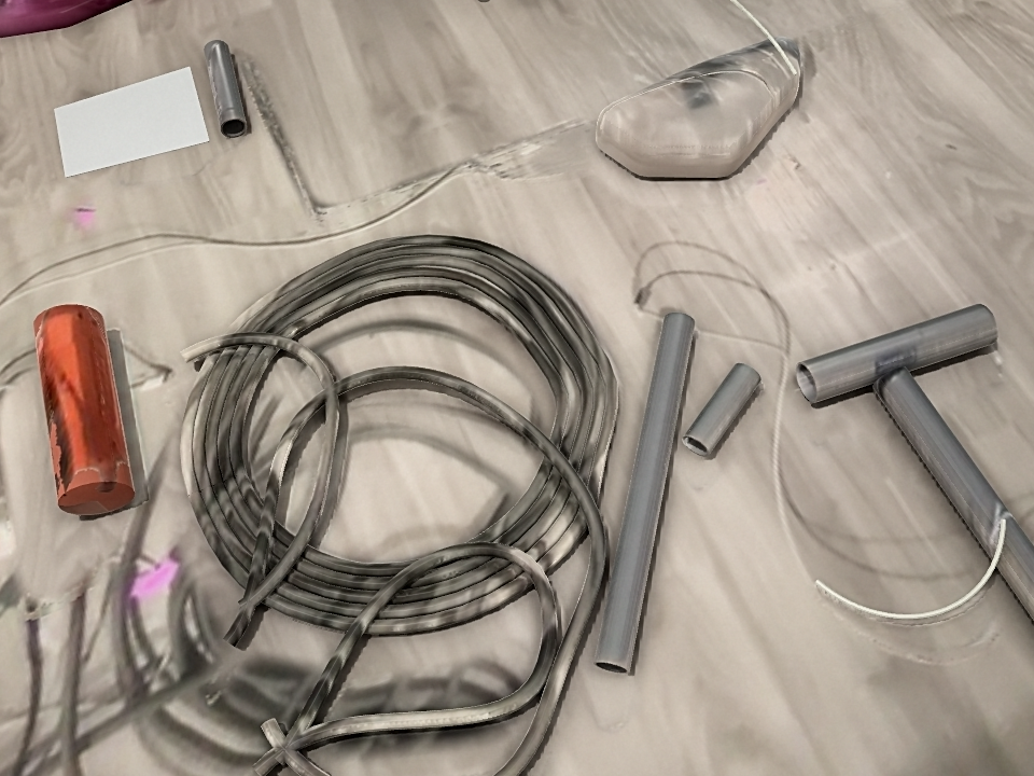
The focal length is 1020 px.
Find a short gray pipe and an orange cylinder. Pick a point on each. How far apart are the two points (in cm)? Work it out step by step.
Short gray pipe: pixel (746, 375), depth ≈ 77.8 cm
Orange cylinder: pixel (86, 439), depth ≈ 77.5 cm
Difference in the image plane ≈ 50.7 cm
Depth difference = 77.8 - 77.5 = 0.3 cm
Distance = √(difference in the image plane² + depth difference²) = √(50.7² + 0.3²) = 50.7 cm
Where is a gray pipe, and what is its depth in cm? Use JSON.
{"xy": [220, 66], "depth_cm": 98.3}
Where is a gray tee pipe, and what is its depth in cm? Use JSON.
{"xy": [970, 332], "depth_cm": 76.7}
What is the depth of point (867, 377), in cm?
76.6
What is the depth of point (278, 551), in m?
0.76
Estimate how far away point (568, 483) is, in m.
0.76
